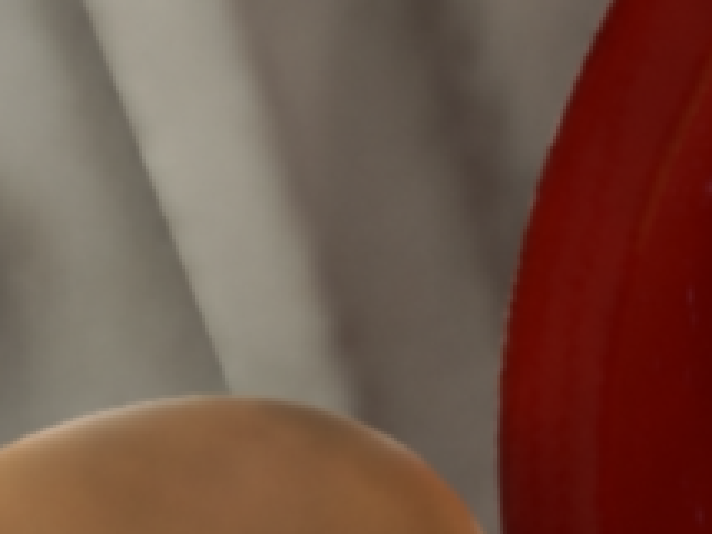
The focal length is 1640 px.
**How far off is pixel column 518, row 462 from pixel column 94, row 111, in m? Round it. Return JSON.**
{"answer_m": 0.08}

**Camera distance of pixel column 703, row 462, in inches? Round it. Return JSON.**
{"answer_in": 5}

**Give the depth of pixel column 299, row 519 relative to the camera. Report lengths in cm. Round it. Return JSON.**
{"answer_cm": 8}

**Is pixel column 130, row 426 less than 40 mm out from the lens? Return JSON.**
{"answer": false}

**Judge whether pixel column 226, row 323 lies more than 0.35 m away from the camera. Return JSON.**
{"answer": false}

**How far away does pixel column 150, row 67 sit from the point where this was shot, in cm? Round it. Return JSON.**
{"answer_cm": 13}

